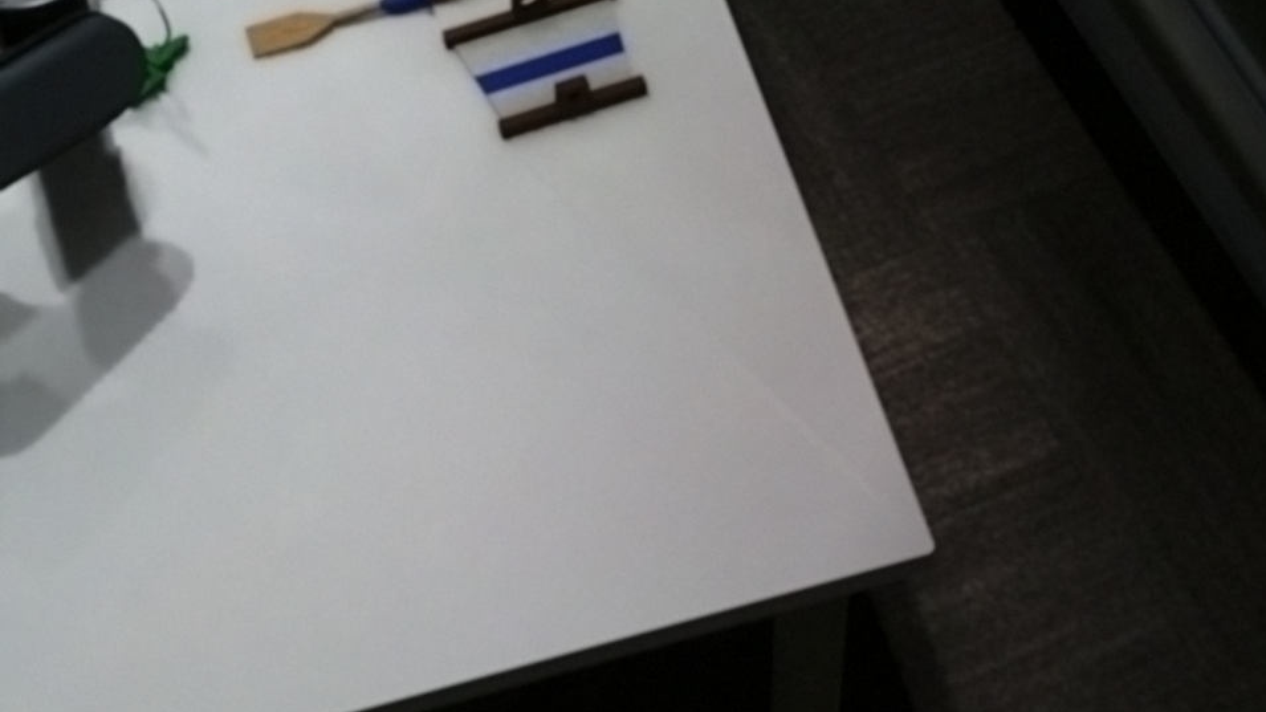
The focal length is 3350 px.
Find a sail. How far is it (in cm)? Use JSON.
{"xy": [577, 70], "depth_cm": 227.4}
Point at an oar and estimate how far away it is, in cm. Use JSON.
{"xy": [277, 31], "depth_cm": 228.0}
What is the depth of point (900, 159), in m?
3.164
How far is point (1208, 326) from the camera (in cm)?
307.4
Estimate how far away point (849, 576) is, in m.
2.074
